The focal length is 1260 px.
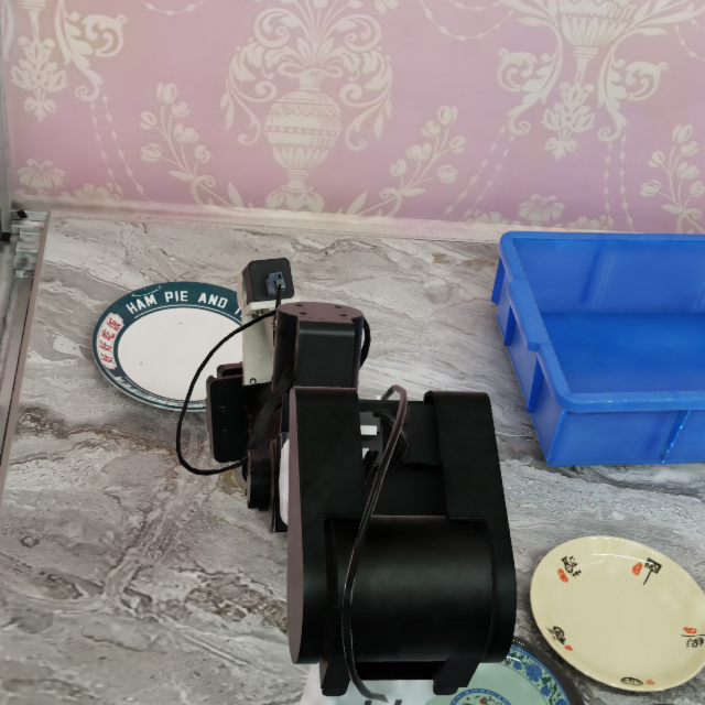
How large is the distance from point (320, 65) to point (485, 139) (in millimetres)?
200

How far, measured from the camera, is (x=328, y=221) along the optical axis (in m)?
1.397

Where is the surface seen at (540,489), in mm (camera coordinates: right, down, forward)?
(169, 123, 1136)

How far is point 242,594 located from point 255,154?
53.1 centimetres

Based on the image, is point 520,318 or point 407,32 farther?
point 407,32

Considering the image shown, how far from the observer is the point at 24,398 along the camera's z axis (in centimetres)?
113.4

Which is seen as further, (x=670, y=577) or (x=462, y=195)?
(x=462, y=195)

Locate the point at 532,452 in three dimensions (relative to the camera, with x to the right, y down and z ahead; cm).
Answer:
(16.7, 9.2, 117.0)

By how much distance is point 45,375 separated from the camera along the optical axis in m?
1.159

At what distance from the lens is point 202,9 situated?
1236 millimetres

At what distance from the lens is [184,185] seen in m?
1.371

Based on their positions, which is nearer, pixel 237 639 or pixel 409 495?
pixel 409 495

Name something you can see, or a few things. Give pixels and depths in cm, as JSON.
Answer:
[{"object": "cream plate", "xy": [648, 636], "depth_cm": 102.3}]

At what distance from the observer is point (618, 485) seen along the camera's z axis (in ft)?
3.781

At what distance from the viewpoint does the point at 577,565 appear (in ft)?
3.492

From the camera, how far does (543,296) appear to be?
1304 mm

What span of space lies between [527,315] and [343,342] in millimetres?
389

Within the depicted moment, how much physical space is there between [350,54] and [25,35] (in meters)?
0.321
